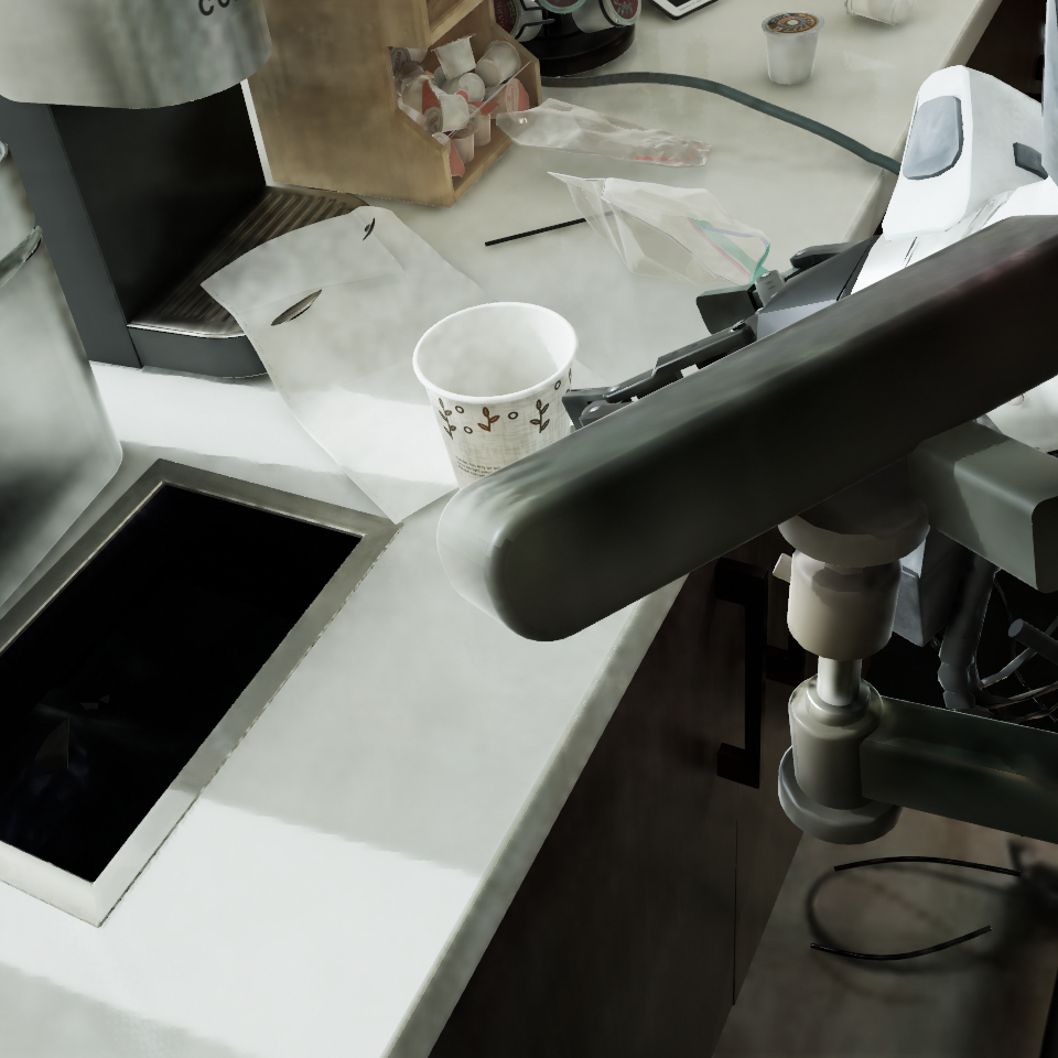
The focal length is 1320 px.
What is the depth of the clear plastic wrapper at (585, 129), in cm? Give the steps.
True span ≈ 17.4 cm
Endpoints: (495, 117), (710, 147)
Span in pixels = √((710 − 495)² + (147 − 117)²) = 217 px
Depth = focal length × true span / span in pixels = 1320 × 17.4 / 217 = 105.8 cm
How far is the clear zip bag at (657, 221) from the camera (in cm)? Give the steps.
True span ≈ 6.4 cm
Endpoints: (651, 276), (662, 185)
Span in pixels = √((662 − 651)² + (276 − 185)²) = 92 px
Depth = focal length × true span / span in pixels = 1320 × 6.4 / 92 = 91.8 cm
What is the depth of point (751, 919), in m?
1.307
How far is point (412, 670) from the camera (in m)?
0.694
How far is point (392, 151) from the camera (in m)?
1.039
